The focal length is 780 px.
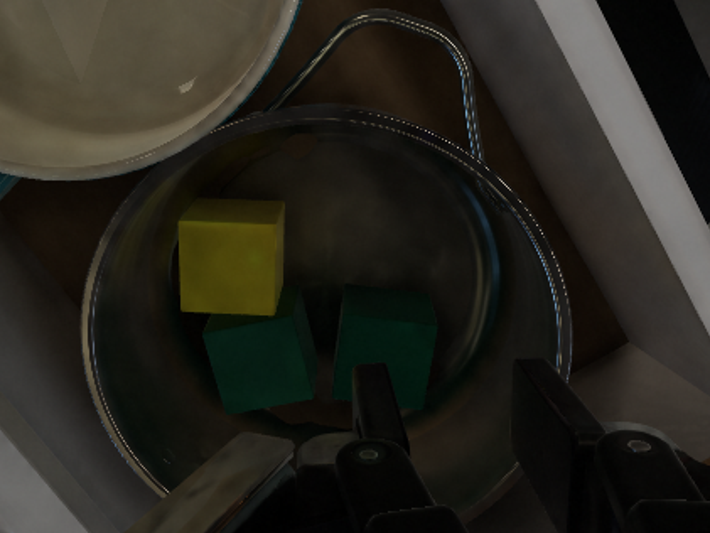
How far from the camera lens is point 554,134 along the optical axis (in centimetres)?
21.8

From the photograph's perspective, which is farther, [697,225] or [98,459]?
[98,459]

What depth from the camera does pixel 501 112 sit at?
25.1 cm

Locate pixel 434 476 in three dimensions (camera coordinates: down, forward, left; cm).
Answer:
(6.6, 24.4, -2.4)

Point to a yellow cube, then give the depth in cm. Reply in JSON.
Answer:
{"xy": [209, 272], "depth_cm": 23.1}

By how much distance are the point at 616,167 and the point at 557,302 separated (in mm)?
36

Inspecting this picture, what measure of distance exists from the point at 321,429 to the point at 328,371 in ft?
0.071

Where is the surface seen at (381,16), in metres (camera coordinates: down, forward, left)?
(-0.059, 0.183, -0.006)

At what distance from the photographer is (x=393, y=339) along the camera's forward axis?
23.9 cm

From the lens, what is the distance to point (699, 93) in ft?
2.402

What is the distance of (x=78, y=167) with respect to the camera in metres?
0.188

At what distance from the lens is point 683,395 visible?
23.8cm

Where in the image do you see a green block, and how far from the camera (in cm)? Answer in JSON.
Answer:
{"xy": [257, 360], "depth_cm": 24.0}

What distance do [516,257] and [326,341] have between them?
7.2 centimetres

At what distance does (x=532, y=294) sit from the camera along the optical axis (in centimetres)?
23.0

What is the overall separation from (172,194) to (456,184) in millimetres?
91

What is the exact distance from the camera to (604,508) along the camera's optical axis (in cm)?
12.8

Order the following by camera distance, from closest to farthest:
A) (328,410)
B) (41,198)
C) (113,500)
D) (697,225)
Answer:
(697,225)
(113,500)
(41,198)
(328,410)

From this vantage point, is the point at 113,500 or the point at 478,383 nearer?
the point at 113,500
